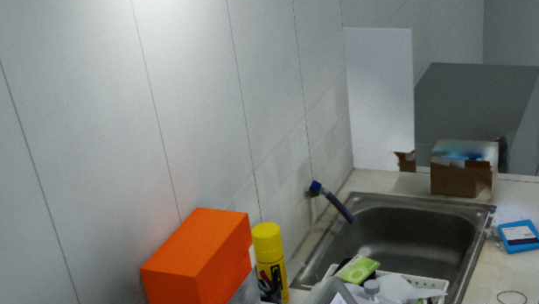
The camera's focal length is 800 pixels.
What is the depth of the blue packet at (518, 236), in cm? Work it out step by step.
Actual size ≈ 9.5 cm
Edge pixels: (501, 240), (538, 233)
Apparent size = √((538 − 501)² + (240 − 233)²) = 38 px
Distance from the camera = focal length × actual size ÷ apparent size = 800 × 9.5 ÷ 38 = 200.0 cm
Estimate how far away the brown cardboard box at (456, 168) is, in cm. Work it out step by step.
Actual size ≈ 18.3 cm
Edge pixels: (430, 167), (497, 171)
Apparent size = √((497 − 430)² + (171 − 167)²) = 67 px
Distance from the camera = focal length × actual size ÷ apparent size = 800 × 18.3 ÷ 67 = 218.5 cm
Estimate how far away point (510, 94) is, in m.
2.728
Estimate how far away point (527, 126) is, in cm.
270.7
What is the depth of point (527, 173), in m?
2.872
